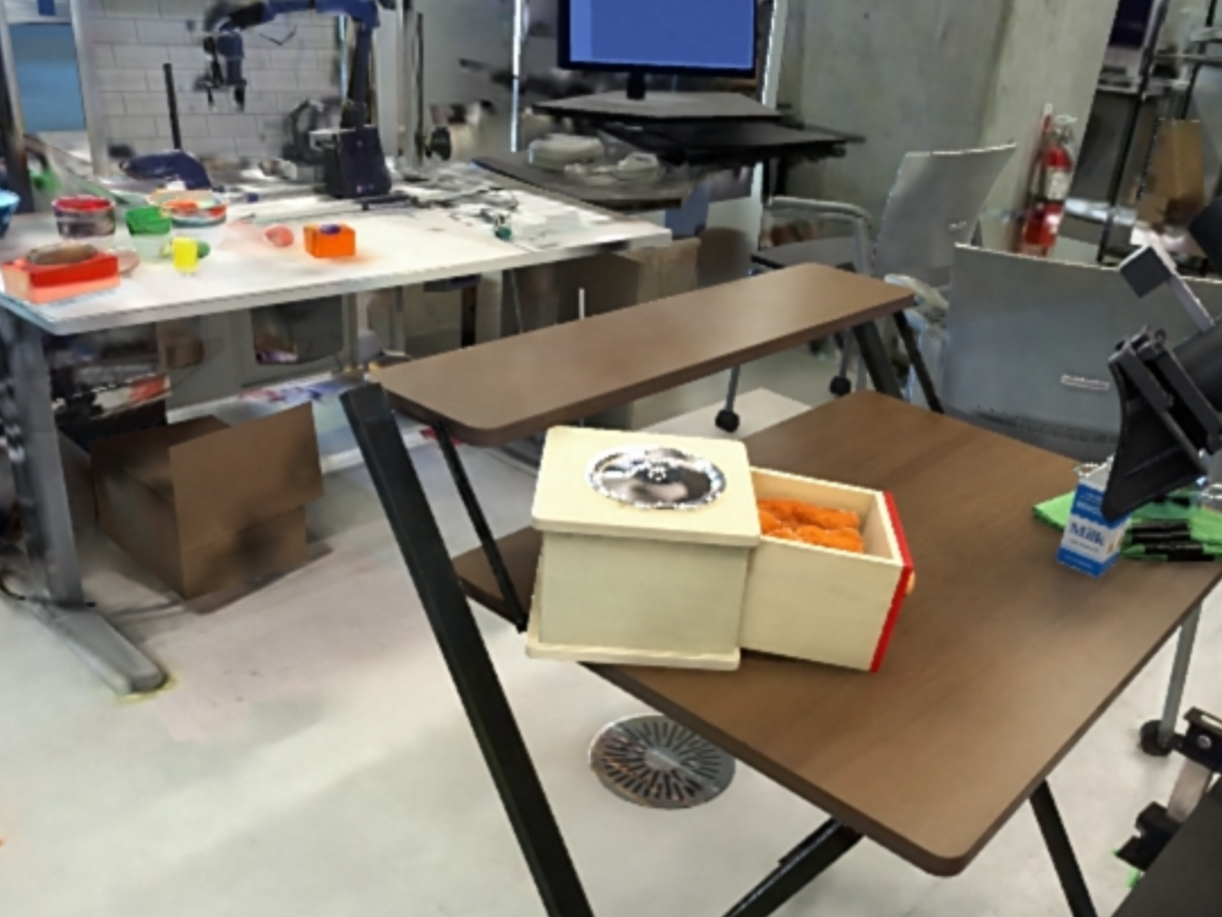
The physical length of the wooden box at (727, 585) comes to roughly 9.7 inches.
